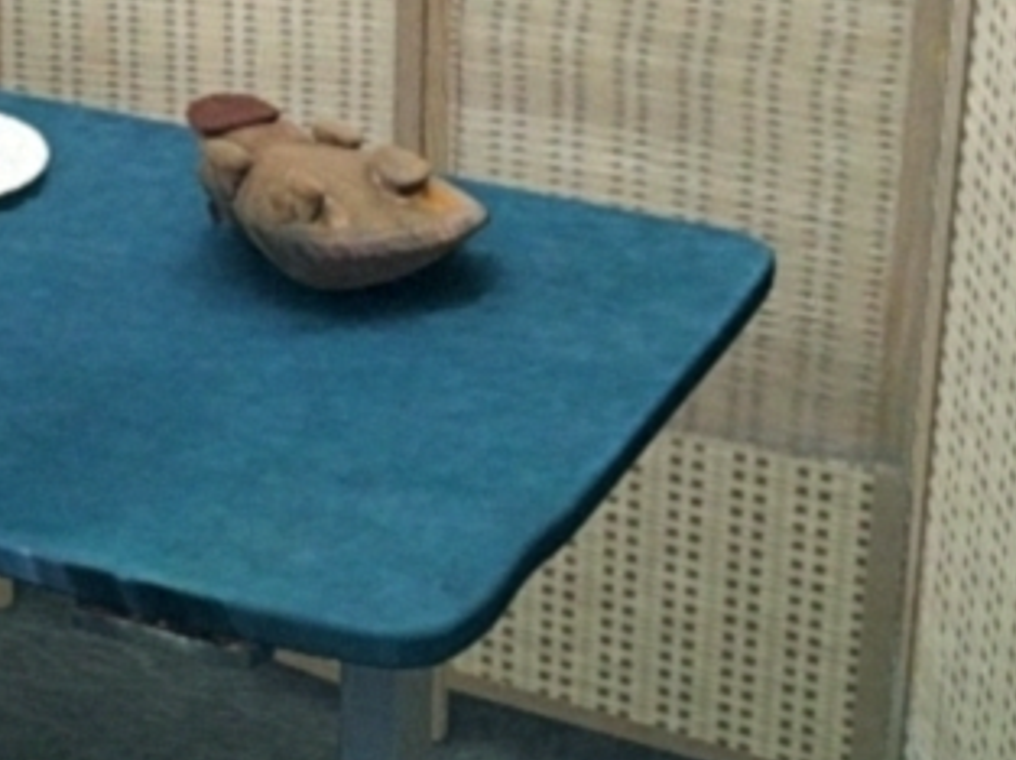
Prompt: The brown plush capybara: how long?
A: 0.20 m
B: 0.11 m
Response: A

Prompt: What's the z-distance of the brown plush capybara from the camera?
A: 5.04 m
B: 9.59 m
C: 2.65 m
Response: C

